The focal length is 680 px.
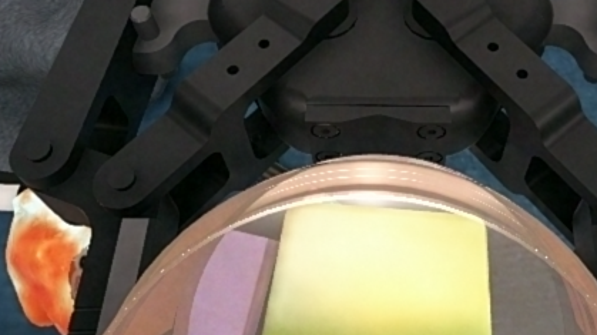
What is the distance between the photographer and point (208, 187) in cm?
16.1

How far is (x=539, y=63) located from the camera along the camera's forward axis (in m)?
0.14

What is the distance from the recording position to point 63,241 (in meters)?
0.31

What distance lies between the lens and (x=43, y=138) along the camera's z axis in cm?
14.7

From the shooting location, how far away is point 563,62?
1.206ft

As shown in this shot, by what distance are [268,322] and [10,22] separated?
0.30 metres

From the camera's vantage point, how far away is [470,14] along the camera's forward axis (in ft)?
0.47

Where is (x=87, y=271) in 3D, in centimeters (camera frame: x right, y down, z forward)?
(-3.8, 1.9, 13.9)

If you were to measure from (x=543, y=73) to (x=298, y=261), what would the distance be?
0.212 ft

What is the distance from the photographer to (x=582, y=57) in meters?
0.16

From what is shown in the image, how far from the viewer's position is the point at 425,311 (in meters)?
0.11

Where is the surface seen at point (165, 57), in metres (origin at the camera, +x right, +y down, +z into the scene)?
(-0.031, -0.027, 0.169)

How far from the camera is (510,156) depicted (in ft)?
0.49

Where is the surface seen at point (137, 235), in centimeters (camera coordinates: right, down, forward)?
(-2.9, 1.2, 13.7)

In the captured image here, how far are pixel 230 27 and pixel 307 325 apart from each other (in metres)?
0.08
